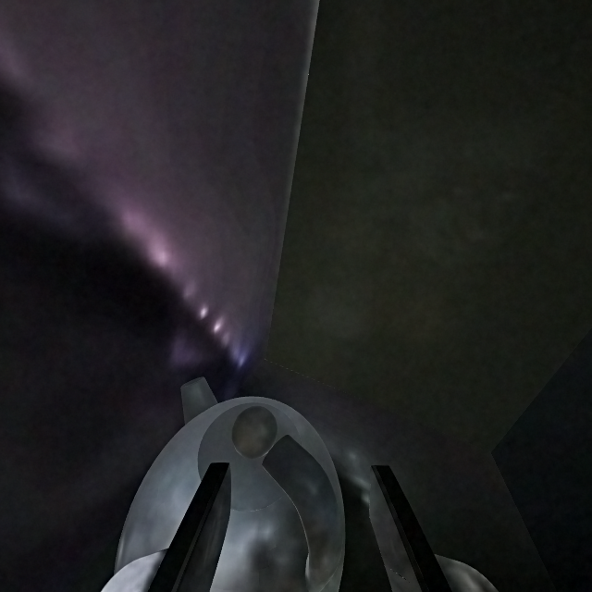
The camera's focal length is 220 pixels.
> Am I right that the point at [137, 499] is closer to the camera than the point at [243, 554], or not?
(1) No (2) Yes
1
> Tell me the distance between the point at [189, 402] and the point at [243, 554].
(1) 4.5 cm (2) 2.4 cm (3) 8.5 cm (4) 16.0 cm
3
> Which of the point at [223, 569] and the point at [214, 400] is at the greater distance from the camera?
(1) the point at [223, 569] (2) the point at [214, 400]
2
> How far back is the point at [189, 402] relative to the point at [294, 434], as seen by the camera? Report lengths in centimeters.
2.1 cm
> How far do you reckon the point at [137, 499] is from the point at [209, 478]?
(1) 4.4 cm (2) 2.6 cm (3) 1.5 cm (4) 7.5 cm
4
